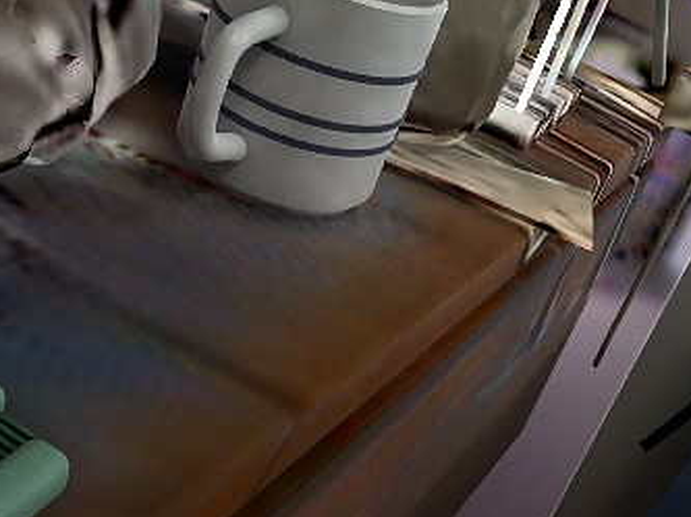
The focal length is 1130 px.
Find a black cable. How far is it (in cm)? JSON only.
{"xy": [650, 443], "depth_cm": 63.9}
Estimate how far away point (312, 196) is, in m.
0.42
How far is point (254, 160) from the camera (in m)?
0.41
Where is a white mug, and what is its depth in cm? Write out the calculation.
Position in the image: (320, 133)
Opposite edges: (201, 33), (406, 110)
Size in pixels = sqrt((406 - 201)^2 + (110 - 33)^2) = 219 px
Actual size: about 8.1 cm
Distance = focal length * actual size / size in pixels = 1130 * 8.1 / 219 = 41.8 cm
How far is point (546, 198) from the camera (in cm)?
52.0
